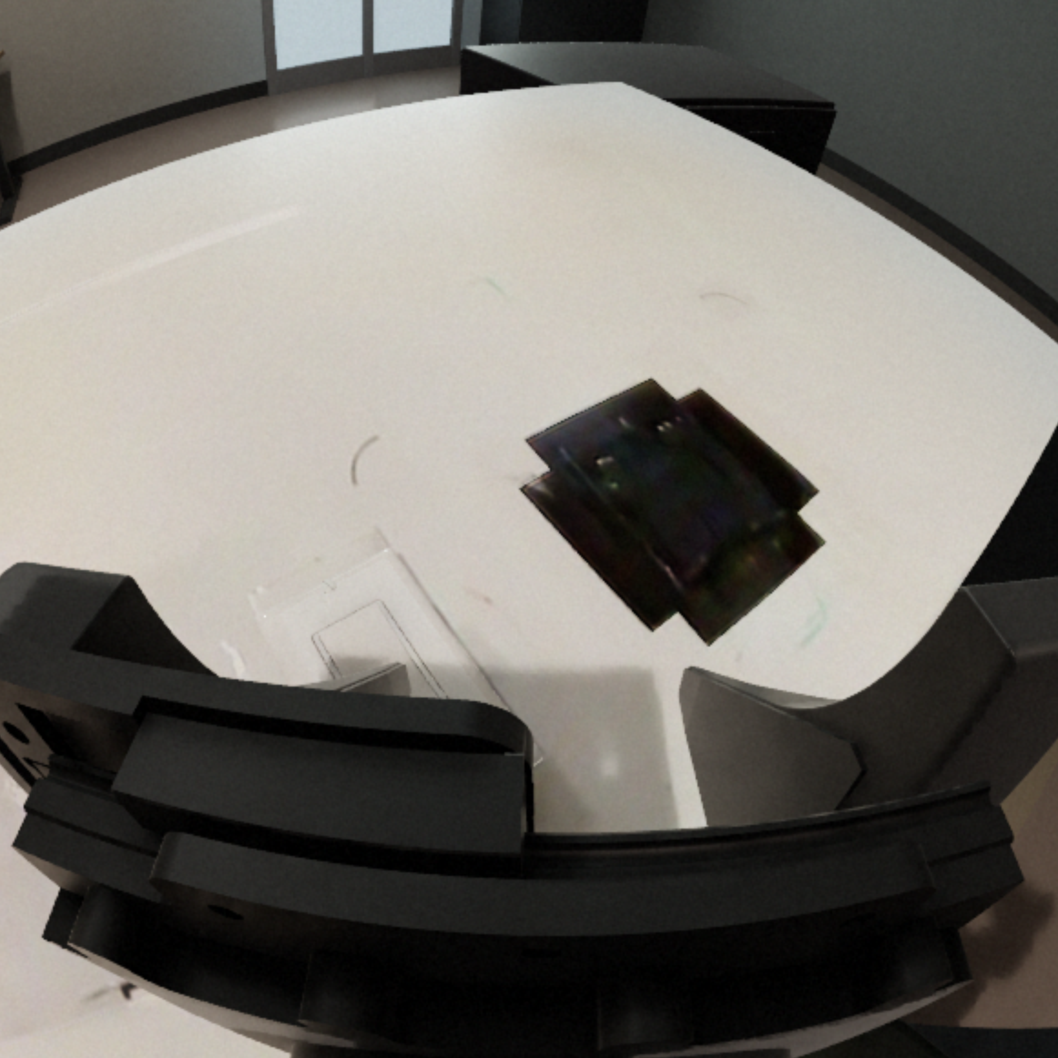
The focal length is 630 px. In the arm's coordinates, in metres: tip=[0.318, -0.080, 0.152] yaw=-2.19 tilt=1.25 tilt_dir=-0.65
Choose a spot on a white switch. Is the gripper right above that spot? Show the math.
White switch: pixel (303, 620)
Where the gripper would land: (525, 748)
Gap right in the picture ≈ -0.090 m
Gap up in the picture ≈ 0.044 m
Picture right, in the arm's axes = (cos(yaw), sin(yaw)) = (cos(-2.19), sin(-2.19)) = (-0.580, -0.814)
Picture up, in the arm's axes = (-sin(yaw), cos(yaw)) = (0.814, -0.580)
Move = gap right · picture right + gap up · picture up = -0.090 · (-0.580, -0.814) + 0.044 · (0.814, -0.580) = (0.088, 0.048) m
New position = tip + move = (0.318, -0.080) + (0.088, 0.048) = (0.406, -0.032) m
Distance to move = √(0.088² + 0.048²) = 0.100 m
Lined up (within 0.02 m)? 0.100 ≥ 0.02, so no
